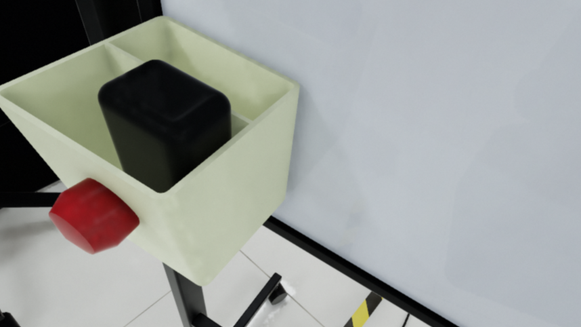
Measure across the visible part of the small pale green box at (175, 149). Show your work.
Real span ≈ 12.8 cm
Opposite edges: (50, 211), (299, 89)
Span in pixels = √((299 - 50)² + (211 - 89)²) = 277 px
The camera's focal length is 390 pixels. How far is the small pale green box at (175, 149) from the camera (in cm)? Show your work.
Distance from the camera = focal length · real span / span in pixels = 390 · 12.8 / 277 = 18.0 cm
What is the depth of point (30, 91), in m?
0.18
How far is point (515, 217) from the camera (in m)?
0.20
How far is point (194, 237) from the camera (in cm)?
18.8
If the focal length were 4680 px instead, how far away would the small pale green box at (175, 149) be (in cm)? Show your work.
Distance from the camera = focal length · real span / span in pixels = 4680 · 12.8 / 277 = 216.3 cm
